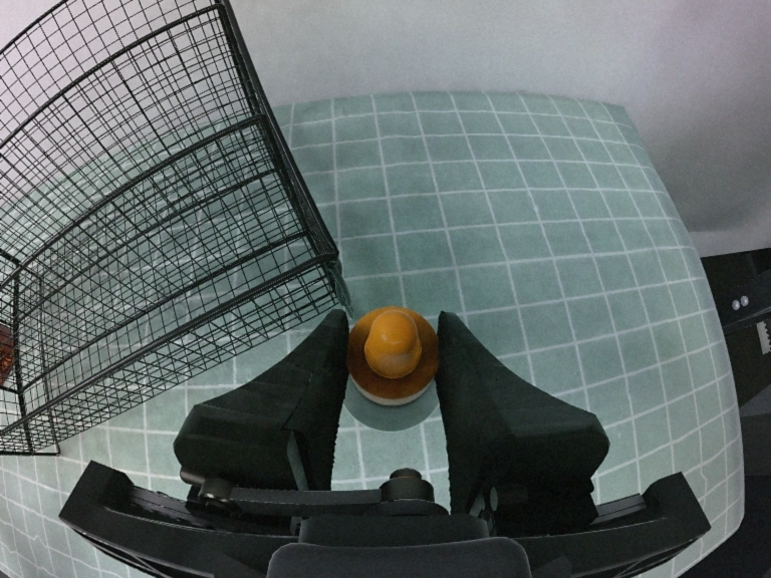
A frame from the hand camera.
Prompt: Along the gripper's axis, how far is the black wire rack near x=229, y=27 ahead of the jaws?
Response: 0.098 m.

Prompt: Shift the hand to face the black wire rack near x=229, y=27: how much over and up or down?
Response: 0.096 m to the left, 0.137 m up.

